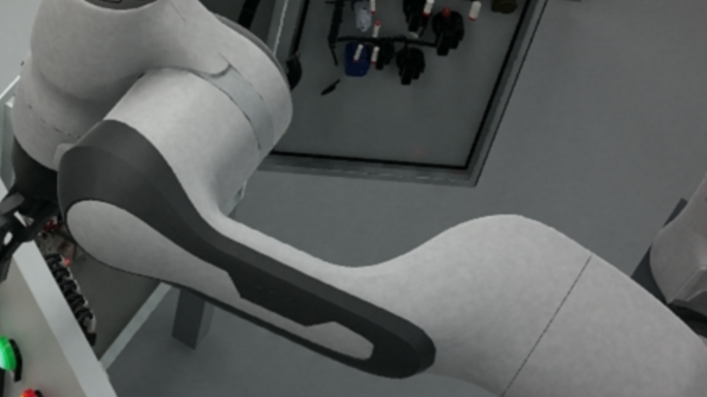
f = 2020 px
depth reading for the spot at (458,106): 8.6 feet
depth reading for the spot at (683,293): 7.1 feet
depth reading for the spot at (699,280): 7.1 feet
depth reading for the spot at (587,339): 4.1 feet
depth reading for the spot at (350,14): 8.1 feet
